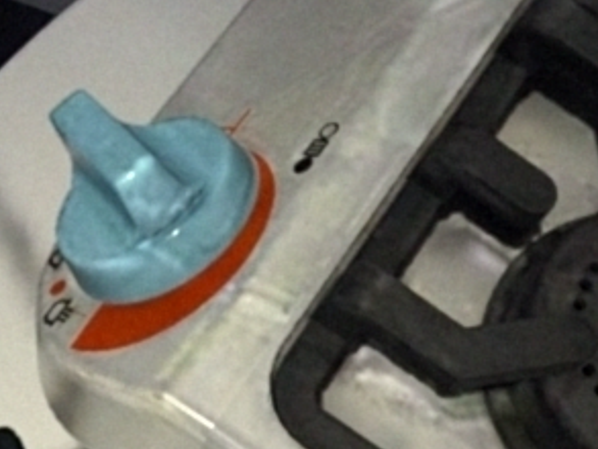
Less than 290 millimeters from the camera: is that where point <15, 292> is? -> no
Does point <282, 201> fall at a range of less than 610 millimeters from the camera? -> yes
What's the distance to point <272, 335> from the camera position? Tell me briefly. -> Maybe 268 millimeters.
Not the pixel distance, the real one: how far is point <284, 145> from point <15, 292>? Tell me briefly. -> roughly 374 millimeters
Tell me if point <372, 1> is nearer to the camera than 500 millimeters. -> yes
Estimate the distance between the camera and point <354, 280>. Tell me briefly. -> Looks like 264 millimeters.
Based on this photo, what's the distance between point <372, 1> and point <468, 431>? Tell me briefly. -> Around 91 millimeters.
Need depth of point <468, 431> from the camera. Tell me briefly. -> Around 300 millimeters.
